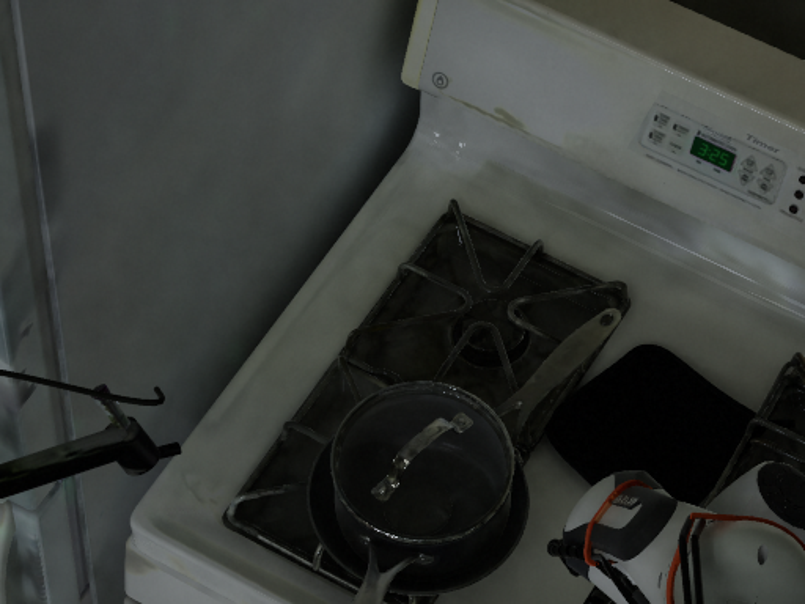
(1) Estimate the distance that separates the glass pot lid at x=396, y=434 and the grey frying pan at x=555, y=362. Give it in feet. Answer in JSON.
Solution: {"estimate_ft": 0.6}
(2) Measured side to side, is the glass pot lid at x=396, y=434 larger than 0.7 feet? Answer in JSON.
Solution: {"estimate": false}
